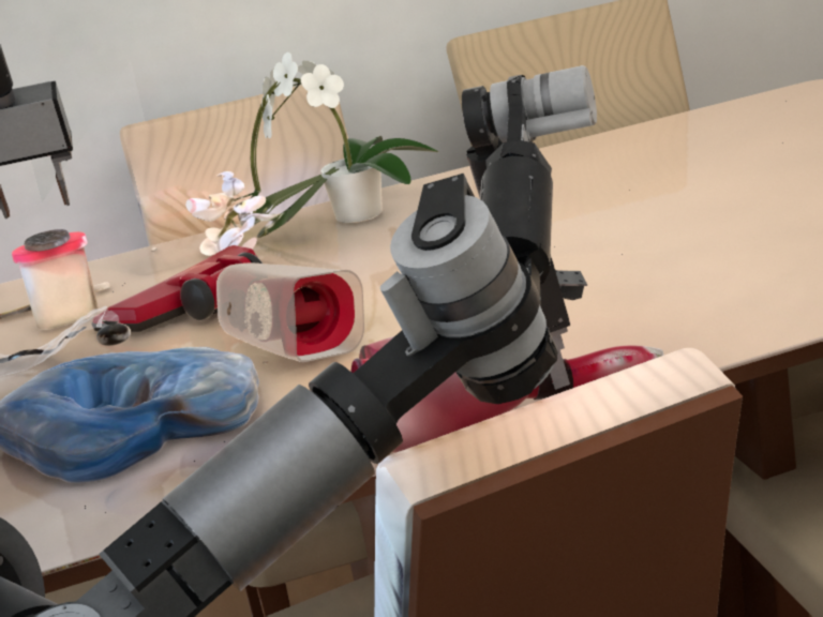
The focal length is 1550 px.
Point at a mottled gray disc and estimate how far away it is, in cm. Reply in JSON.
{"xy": [48, 237], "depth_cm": 211.8}
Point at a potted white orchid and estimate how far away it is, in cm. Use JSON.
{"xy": [342, 185], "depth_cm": 231.6}
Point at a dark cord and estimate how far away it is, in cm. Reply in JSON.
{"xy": [24, 359], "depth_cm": 202.3}
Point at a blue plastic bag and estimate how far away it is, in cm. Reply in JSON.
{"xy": [66, 411], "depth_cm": 173.4}
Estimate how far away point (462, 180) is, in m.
1.14
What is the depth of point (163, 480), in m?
1.65
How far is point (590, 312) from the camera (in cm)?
187.3
